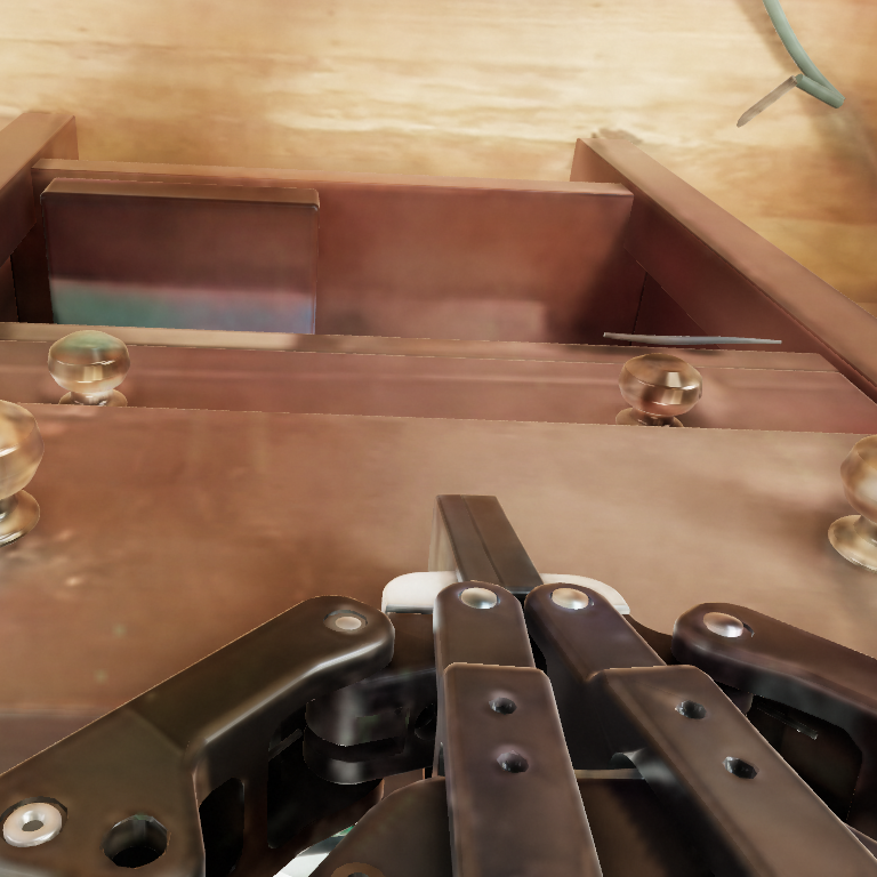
Tell me if the tool tip is pointed at the surface at column 570, row 436 with no more than 2 cm of miss. Reply YES or NO.
Answer: NO
what's the forward distance to the surface at column 570, row 436 from the fingertips along the approach axis
A rough figure will do.
Answer: ~6 cm
Suppose you drive the end effector forward by 77 cm. Would you still come up short of the surface at column 299, row 268? Reply YES or NO.
Answer: NO
With respect to the gripper, is the surface at column 299, row 268 located on the left or on the right?
Answer: left
